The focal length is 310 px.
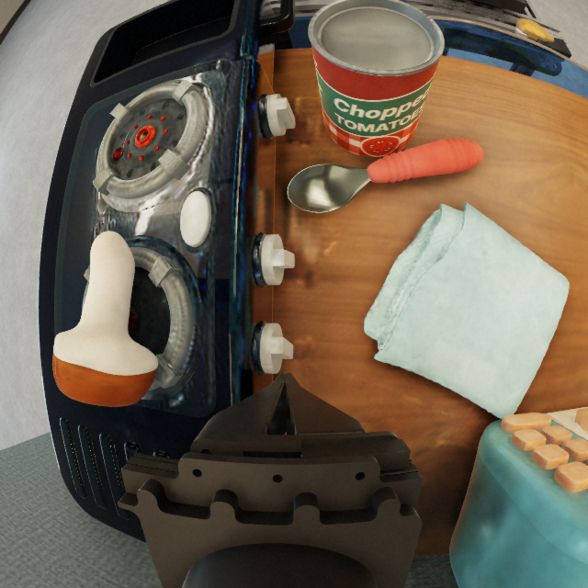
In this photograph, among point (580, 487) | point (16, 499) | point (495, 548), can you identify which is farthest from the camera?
point (16, 499)

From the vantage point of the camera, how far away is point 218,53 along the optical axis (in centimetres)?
14.8

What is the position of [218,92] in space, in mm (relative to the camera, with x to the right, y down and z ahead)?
(-44, -118, 149)

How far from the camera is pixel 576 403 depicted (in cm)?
15.1

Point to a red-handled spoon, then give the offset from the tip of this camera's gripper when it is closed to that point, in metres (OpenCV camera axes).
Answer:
(461, 155), offset (0.109, -0.135, -0.002)

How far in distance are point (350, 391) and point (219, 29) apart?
0.305 meters

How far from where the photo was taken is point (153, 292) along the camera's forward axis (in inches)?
5.87

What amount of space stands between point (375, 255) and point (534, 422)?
0.482 feet

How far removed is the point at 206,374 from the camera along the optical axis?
0.472 feet

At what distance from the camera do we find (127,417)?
15.1 centimetres

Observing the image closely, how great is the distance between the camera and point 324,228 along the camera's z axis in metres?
0.188

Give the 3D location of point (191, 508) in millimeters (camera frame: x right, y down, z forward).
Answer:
(-26, 55, 62)

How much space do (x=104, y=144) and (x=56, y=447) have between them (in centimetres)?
22.6

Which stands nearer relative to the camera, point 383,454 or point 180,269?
point 383,454

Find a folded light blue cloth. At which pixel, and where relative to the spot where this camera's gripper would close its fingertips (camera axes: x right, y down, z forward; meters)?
[480, 320], offset (0.116, -0.033, 0.000)

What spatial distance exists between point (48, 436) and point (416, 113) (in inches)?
20.23

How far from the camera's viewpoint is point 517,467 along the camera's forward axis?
99mm

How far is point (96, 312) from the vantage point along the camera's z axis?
11.8cm

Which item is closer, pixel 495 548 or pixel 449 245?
pixel 495 548
